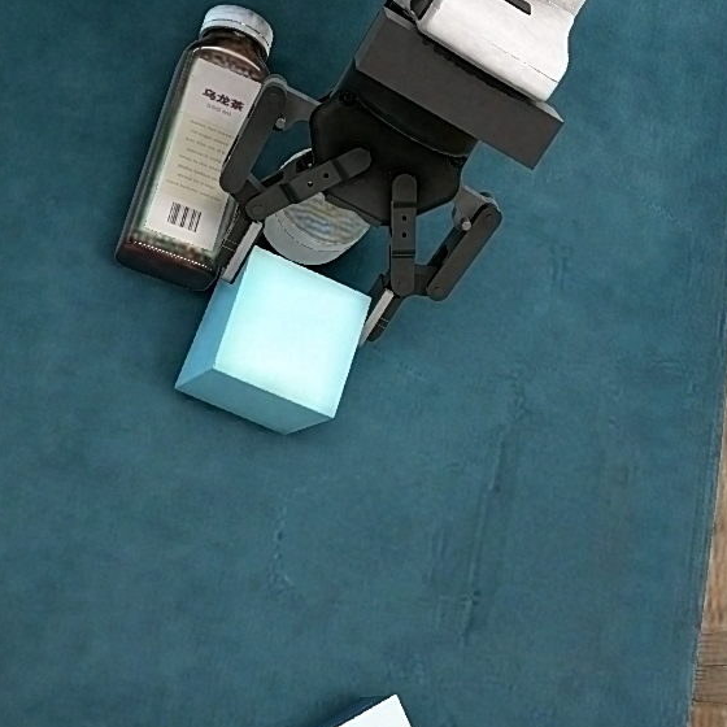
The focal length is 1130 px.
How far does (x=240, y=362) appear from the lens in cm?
56.8

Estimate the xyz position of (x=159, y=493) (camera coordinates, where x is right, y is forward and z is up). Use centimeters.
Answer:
(-10.8, 60.9, -6.9)

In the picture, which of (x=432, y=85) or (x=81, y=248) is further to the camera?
(x=81, y=248)

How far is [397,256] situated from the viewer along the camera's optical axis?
0.58 meters

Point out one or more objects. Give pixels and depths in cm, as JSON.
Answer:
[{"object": "round jar", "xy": [275, 233], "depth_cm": 65.0}, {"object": "light blue cube", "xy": [292, 340], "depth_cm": 58.0}]

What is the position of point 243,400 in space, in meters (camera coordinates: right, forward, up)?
(-0.063, 0.600, -0.019)

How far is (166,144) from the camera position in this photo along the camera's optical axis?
61.3 cm

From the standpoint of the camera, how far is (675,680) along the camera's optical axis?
27.71 inches

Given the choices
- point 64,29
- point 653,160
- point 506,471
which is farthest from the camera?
point 653,160

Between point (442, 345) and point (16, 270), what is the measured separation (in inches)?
9.88

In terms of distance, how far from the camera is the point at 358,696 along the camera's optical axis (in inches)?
24.62

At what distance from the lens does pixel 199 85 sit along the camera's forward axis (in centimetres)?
62.6

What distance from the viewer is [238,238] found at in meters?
0.58

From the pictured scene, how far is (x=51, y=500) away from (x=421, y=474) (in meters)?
0.21

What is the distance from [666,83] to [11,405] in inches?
20.25

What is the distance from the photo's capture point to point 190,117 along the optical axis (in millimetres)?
620

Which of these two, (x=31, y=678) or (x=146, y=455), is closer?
(x=31, y=678)

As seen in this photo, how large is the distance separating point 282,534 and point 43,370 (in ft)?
0.51
